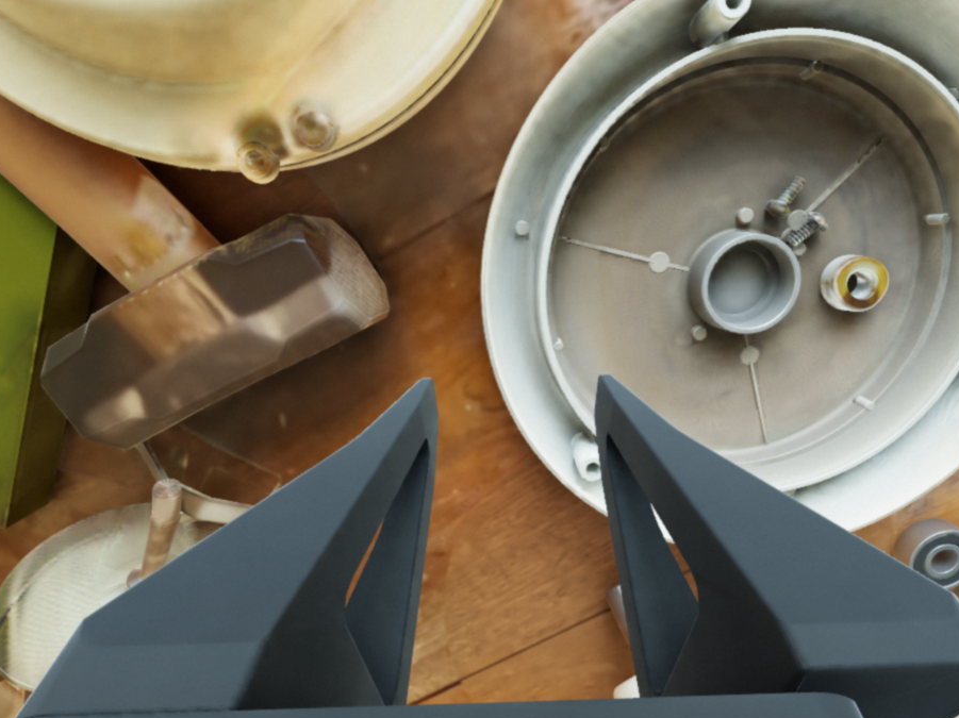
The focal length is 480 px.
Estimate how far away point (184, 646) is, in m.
0.04
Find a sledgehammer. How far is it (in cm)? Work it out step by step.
Position in the image: (252, 289)
Edges: (85, 438), (179, 201)
Size in the image = √((179 - 85)² + (438 - 201)²) = 255 px
Real size ≈ 8.2 cm
Distance from the camera = focal length · real size / size in the image = 480 · 8.2 / 255 = 15.4 cm
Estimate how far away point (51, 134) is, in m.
0.14
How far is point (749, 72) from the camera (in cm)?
16.6
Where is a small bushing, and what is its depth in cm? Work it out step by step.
Position in the image: (869, 280)
Edges: (854, 255), (854, 311)
Size in the image = 311 - 255 = 56 px
Real size ≈ 2.1 cm
Distance from the camera = focal length · real size / size in the image = 480 · 2.1 / 56 = 18.0 cm
